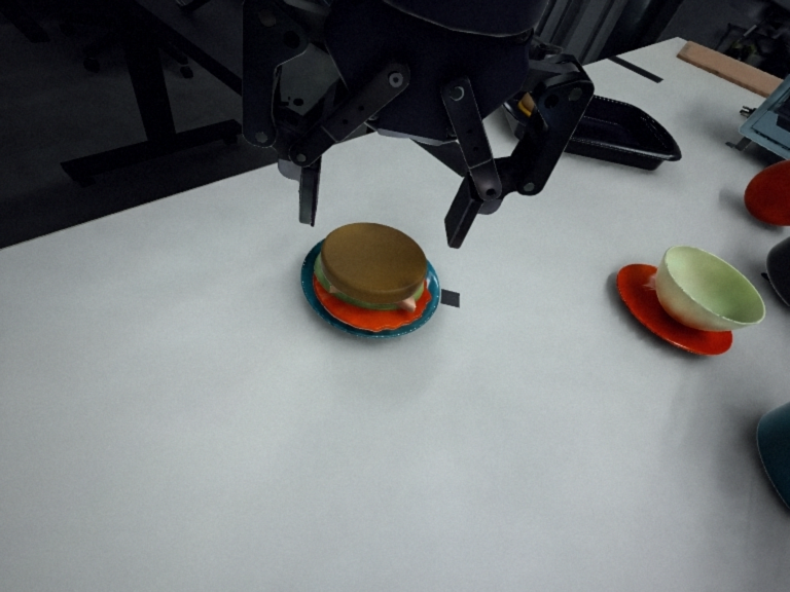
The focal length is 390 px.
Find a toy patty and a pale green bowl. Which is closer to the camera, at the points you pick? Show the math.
Toy patty: at (392, 269), depth ≈ 24.1 cm
Pale green bowl: at (692, 294), depth ≈ 34.9 cm
Depths: 24.1 < 34.9
Answer: toy patty
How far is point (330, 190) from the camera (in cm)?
34.7
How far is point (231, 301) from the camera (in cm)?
25.4
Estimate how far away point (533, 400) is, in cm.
25.9
